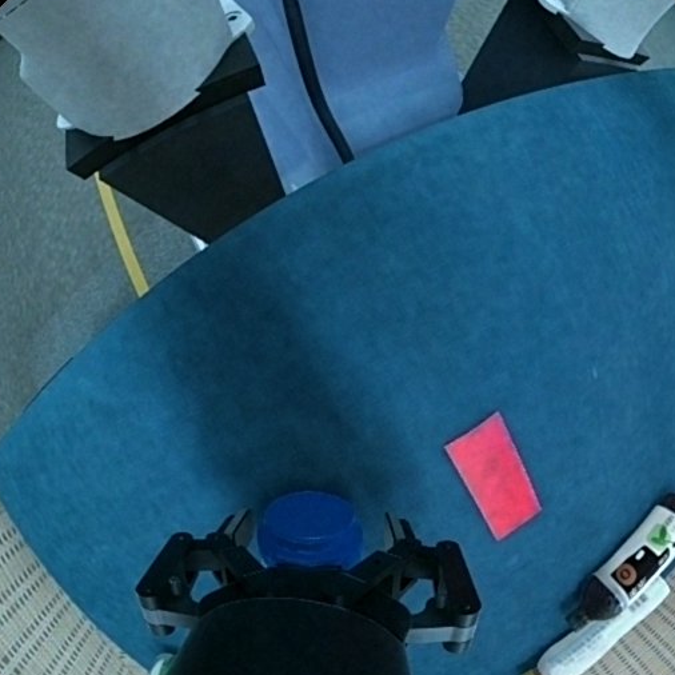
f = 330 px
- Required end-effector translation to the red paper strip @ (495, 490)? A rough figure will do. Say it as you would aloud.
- Right: thirteen centimetres; up: one centimetre; forward: two centimetres.
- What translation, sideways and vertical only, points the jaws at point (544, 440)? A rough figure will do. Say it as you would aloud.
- Right: seventeen centimetres; up: four centimetres.
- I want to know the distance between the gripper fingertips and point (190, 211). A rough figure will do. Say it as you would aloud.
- Thirty-four centimetres.
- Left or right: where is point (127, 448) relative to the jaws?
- Left.
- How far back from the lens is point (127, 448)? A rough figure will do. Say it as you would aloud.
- Twenty-one centimetres.
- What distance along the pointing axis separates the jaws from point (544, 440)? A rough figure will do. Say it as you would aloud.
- Two centimetres.
